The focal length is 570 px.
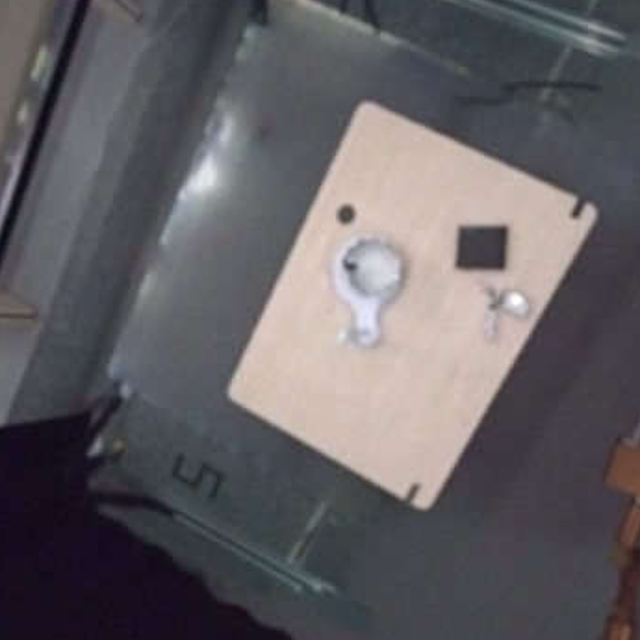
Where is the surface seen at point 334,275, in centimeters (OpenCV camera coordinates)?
(6.3, -10.0, 140.1)

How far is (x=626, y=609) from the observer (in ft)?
3.31

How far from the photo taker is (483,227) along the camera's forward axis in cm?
129.7

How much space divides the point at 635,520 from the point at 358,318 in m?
0.73

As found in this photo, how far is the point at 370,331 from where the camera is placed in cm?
137.3

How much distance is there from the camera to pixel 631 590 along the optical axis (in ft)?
3.32

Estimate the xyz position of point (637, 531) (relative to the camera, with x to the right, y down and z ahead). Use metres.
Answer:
(0.623, 0.402, 1.002)

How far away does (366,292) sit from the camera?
1.35m

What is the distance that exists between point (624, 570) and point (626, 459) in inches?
9.32

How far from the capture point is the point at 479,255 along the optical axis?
129.7cm

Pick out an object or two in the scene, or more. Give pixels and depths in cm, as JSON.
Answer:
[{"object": "black wallet", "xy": [492, 251], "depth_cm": 128.8}, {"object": "white bowl", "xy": [377, 260], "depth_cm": 136.3}]

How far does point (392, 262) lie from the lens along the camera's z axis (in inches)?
52.90

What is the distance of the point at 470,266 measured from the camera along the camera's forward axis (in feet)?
4.27

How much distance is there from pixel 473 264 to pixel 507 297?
0.351 feet
